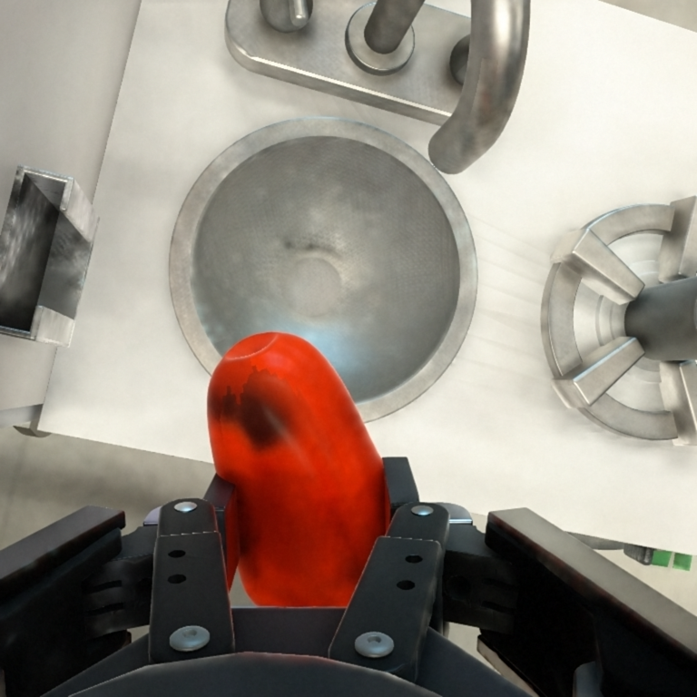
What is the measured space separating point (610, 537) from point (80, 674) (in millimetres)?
355

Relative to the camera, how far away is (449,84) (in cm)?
37.9

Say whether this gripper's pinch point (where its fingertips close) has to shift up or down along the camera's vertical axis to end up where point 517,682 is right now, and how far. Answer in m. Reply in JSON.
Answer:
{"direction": "down", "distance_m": 0.025}

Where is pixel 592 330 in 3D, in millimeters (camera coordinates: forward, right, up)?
(405, 137, 10)

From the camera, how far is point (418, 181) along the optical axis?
15.42 inches

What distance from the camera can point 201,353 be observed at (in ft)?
1.20

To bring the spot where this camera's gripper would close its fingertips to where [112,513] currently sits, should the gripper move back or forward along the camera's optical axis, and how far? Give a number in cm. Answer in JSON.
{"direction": "back", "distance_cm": 5.1}

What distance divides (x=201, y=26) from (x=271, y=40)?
0.04 m

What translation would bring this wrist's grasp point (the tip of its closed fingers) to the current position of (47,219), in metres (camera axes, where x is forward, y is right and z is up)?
(0.080, -0.108, 0.091)

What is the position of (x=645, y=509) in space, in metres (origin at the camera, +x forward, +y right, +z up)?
(0.408, 0.168, -0.091)

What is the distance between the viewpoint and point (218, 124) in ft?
1.22

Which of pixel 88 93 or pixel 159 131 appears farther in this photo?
pixel 159 131

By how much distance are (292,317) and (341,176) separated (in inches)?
3.51

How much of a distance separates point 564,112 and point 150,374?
270mm

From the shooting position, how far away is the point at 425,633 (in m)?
0.11

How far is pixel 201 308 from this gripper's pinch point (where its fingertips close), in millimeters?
198

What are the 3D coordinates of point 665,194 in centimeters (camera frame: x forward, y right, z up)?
(41.8, 18.4, 8.9)

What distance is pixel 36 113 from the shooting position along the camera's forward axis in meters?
0.25

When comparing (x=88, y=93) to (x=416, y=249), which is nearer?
(x=88, y=93)

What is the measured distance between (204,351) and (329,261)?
0.12 meters

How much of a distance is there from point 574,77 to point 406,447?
231 millimetres

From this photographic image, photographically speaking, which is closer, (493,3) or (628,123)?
(493,3)

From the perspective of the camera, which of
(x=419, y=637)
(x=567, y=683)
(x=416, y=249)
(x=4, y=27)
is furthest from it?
(x=416, y=249)

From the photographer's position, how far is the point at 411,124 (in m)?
0.39

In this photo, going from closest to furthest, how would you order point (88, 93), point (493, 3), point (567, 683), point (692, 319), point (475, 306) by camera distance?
point (567, 683), point (493, 3), point (88, 93), point (692, 319), point (475, 306)

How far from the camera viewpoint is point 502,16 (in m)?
0.23

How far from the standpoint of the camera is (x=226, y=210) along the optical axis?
0.39 meters
